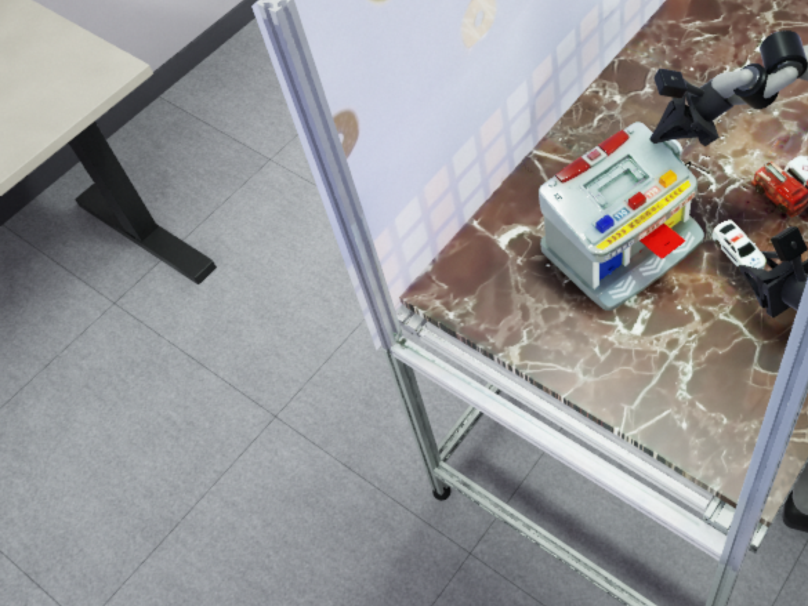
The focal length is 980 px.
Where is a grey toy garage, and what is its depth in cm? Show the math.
Pixel: (638, 196)
Endpoints: (555, 264), (686, 167)
Size in pixels = sqrt((686 - 555)^2 + (264 - 167)^2) = 163 px
Actual size: about 27.7 cm
Depth = focal length * actual size / size in pixels = 980 * 27.7 / 163 = 166.5 cm
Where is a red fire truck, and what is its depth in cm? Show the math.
Pixel: (796, 193)
Endpoints: (758, 169), (804, 209)
Size in pixels = sqrt((804 - 758)^2 + (209 - 169)^2) = 61 px
Actual size: about 10.8 cm
Depth = focal length * actual size / size in pixels = 980 * 10.8 / 61 = 173.5 cm
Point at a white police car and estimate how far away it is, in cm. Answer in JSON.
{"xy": [725, 239], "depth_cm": 163.1}
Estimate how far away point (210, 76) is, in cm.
312.5
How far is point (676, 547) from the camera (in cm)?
216.2
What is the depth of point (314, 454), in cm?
233.8
